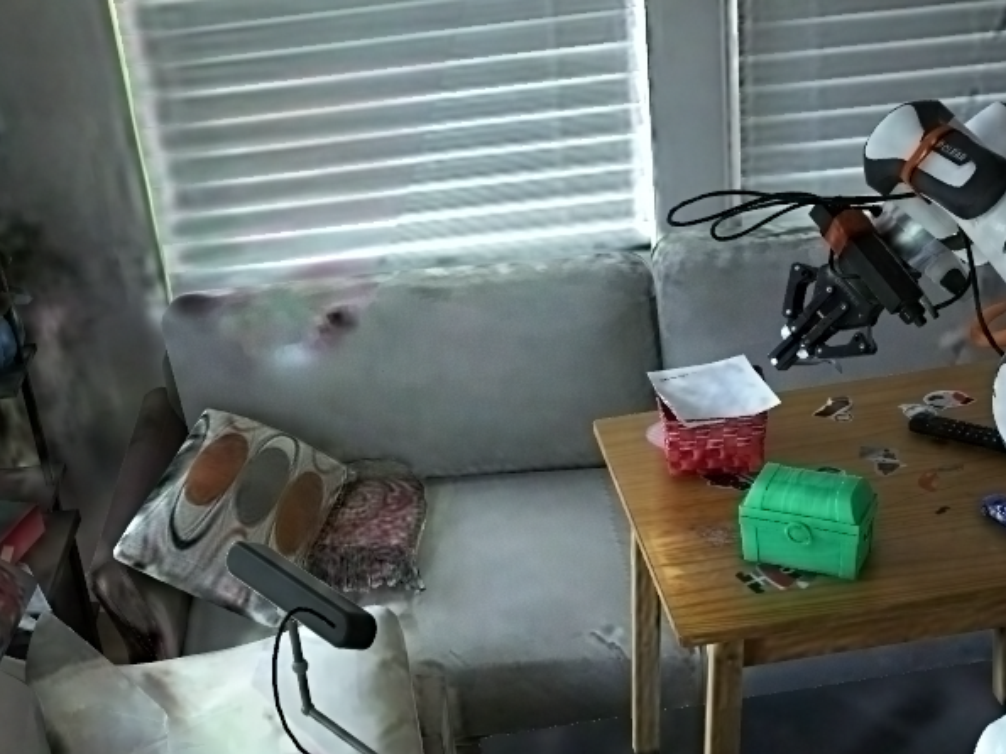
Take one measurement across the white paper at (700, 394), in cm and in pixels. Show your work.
Physical size ≈ 12.5 cm
Edges: (664, 401), (765, 382)
Apparent size = sqrt((765 - 664)^2 + (401 - 382)^2) = 103 px
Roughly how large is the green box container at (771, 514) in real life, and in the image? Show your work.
Physical size ≈ 15.1 cm
Edges: (739, 509), (874, 530)
Apparent size = sqrt((874 - 739)^2 + (530 - 509)^2) = 137 px
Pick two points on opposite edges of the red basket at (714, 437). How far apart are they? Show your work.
Physical size ≈ 12.3 cm
Edges: (663, 432), (763, 443)
Apparent size = sqrt((763 - 663)^2 + (443 - 432)^2) = 101 px
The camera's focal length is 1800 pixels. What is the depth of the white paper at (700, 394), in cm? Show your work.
Depth = focal length * physical size / apparent size = 1800 * 12.5 / 103 = 218.4 cm
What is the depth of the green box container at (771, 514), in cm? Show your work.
Depth = focal length * physical size / apparent size = 1800 * 15.1 / 137 = 198.4 cm
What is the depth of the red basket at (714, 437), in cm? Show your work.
Depth = focal length * physical size / apparent size = 1800 * 12.3 / 101 = 219.2 cm
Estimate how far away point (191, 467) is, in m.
3.01
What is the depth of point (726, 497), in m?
2.18
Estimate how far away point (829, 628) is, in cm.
200.5
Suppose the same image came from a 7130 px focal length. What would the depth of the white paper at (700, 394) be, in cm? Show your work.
Depth = focal length * physical size / apparent size = 7130 * 12.5 / 103 = 865.3 cm
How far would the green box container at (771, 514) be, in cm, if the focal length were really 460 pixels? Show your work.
Depth = focal length * physical size / apparent size = 460 * 15.1 / 137 = 50.7 cm
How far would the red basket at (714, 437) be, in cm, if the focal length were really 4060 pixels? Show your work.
Depth = focal length * physical size / apparent size = 4060 * 12.3 / 101 = 494.4 cm
